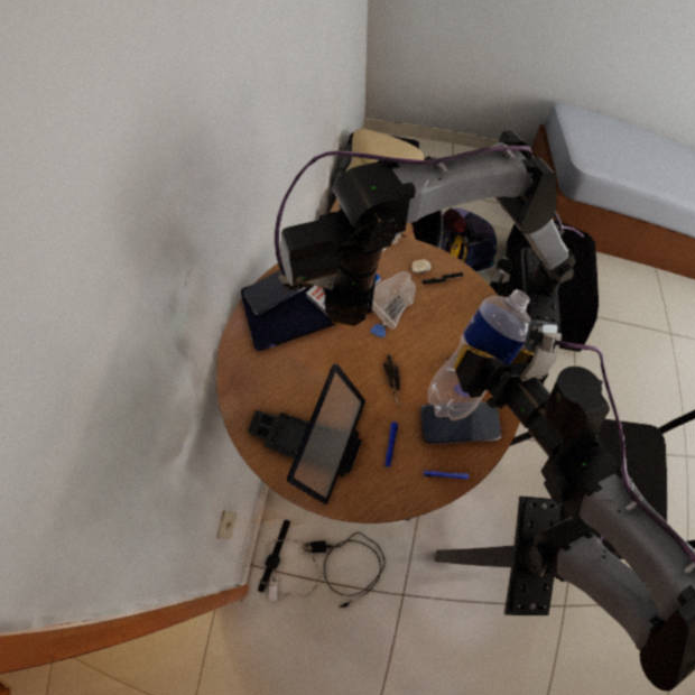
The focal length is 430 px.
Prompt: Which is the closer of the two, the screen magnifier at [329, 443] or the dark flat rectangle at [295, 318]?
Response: the screen magnifier

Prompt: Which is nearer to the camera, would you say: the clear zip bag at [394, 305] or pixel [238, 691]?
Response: the clear zip bag at [394, 305]

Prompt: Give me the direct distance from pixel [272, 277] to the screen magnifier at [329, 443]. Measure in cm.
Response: approx. 38.3 centimetres

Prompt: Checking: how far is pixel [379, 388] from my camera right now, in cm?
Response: approx. 77.2 centimetres

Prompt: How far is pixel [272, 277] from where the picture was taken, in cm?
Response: approx. 86.4 centimetres

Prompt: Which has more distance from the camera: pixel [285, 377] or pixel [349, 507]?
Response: pixel [285, 377]

